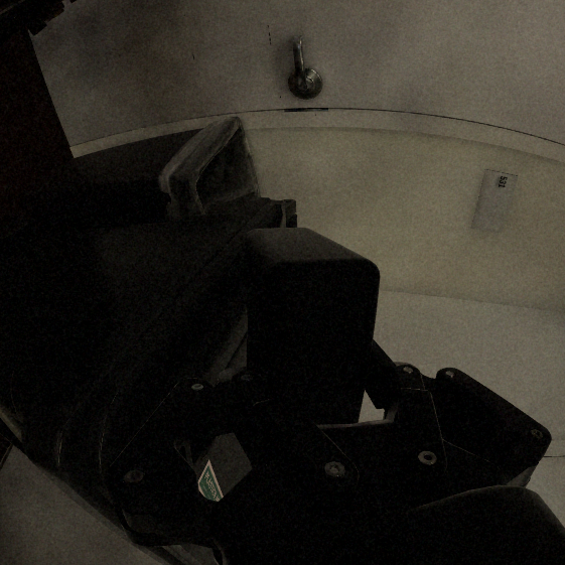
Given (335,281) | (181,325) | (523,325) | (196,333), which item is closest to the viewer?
(335,281)

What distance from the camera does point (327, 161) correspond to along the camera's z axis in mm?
890

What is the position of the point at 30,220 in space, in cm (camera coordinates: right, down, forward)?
(-68.4, -18.9, 69.1)

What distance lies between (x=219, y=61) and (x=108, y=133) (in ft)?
1.551

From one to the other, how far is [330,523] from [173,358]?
8.95 inches

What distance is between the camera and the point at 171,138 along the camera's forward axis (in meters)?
0.808

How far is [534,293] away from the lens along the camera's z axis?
994 millimetres

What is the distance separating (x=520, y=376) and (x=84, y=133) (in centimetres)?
170.4

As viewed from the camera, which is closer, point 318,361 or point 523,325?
point 318,361

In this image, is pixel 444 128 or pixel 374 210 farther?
pixel 374 210

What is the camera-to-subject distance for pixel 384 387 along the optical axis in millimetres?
133

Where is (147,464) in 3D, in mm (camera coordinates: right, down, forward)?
(-33, 46, 68)

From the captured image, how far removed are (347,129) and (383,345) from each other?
0.657 metres

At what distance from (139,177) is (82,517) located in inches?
36.14

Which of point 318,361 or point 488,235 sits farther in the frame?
point 488,235

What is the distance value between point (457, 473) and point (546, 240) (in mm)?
1169

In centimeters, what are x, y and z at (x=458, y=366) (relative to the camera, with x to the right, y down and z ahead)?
(56.8, 25.1, 90.7)

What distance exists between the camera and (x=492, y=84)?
60.2cm

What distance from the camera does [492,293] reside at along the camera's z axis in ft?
3.450

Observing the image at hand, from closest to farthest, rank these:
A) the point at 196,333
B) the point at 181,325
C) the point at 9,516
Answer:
the point at 181,325, the point at 196,333, the point at 9,516

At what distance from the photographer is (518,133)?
2.183 ft

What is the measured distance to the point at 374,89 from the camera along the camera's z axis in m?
0.707

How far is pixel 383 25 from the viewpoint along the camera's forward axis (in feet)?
1.921
